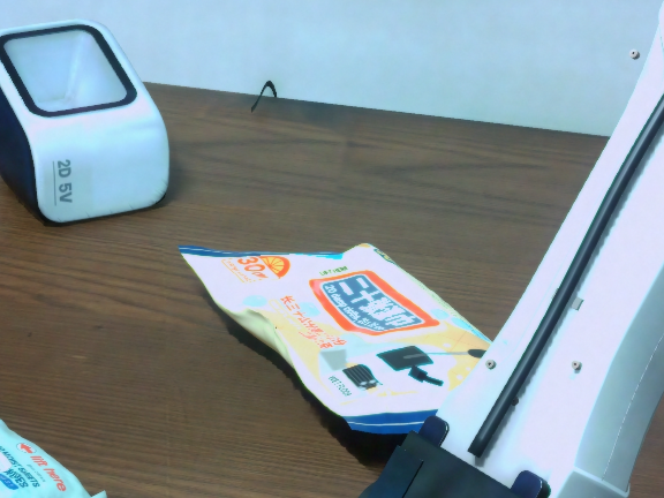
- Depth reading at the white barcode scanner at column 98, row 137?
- 1.3 m
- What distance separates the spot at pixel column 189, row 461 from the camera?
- 1.1 m
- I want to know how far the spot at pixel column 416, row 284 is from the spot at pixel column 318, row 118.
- 0.3 m
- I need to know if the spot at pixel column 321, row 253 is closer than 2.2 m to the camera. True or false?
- true
